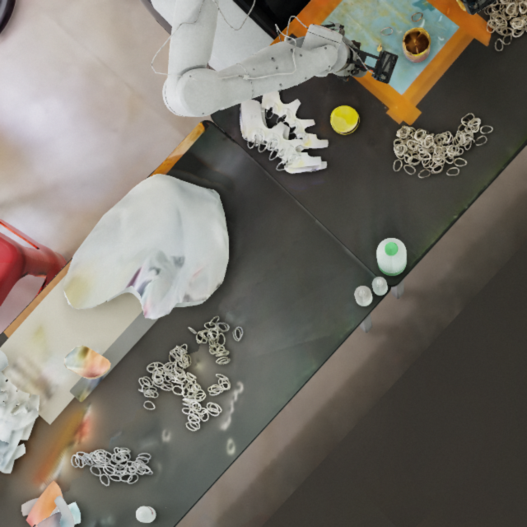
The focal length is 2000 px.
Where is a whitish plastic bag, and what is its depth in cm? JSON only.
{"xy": [170, 231], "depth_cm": 459.2}
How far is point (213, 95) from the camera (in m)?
4.206
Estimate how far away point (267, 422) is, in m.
4.584
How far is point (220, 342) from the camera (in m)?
4.617
